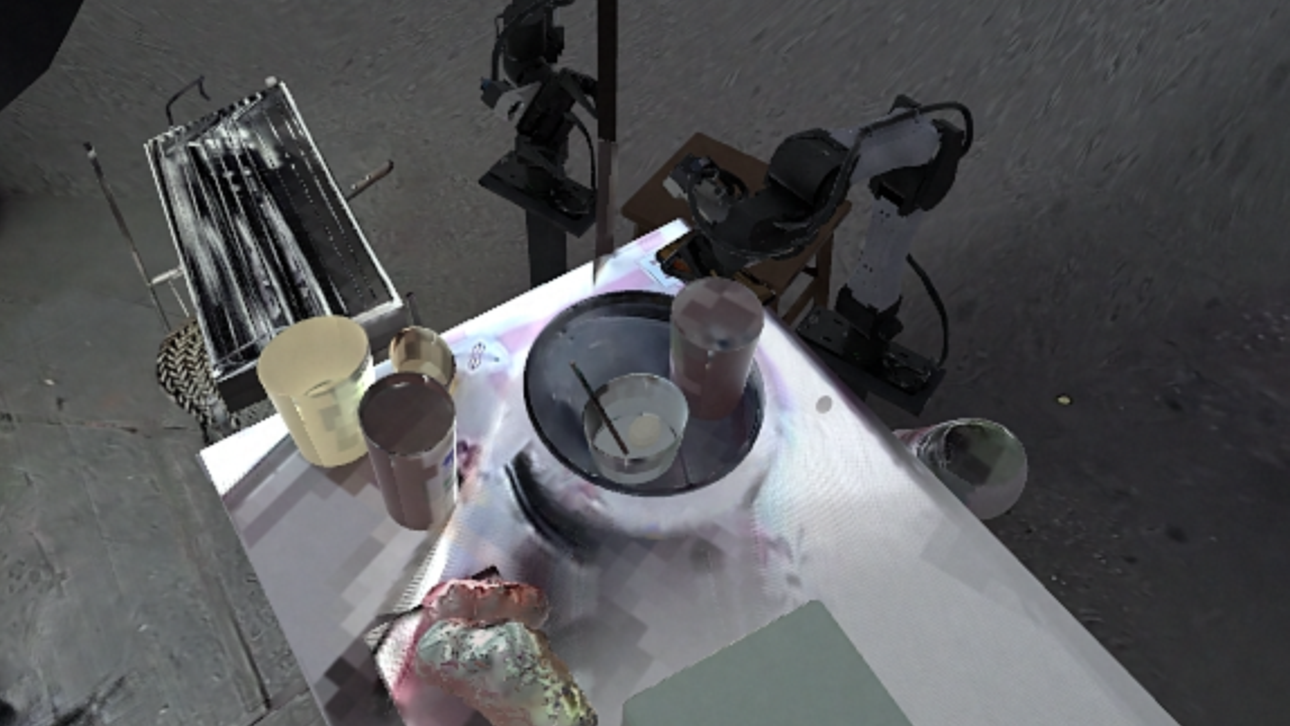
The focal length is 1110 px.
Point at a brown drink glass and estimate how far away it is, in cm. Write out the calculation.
Pixel: (410, 416)
Endpoints: (368, 450), (456, 450)
Apparent size = 456 - 368 = 88 px
Real size ~ 8.5 cm
Distance from the camera = focal length * real size / apparent size = 1110 * 8.5 / 88 = 107.2 cm
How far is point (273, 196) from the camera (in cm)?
154.5
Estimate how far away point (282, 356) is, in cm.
117.5
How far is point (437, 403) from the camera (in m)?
1.113
